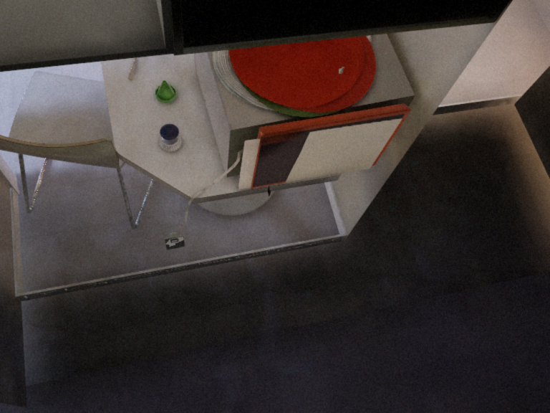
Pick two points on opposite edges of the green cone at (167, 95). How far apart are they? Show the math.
Real size: about 6.6 cm
Opposite edges: (157, 87), (173, 100)
Apparent size = sqrt((173 - 157)^2 + (100 - 87)^2) = 21 px
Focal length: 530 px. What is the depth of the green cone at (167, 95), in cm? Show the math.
Depth = focal length * real size / apparent size = 530 * 6.6 / 21 = 166.6 cm
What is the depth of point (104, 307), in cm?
218.3
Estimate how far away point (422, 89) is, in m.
1.519
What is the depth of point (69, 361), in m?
2.082
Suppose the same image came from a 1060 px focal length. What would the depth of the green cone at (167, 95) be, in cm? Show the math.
Depth = focal length * real size / apparent size = 1060 * 6.6 / 21 = 333.1 cm
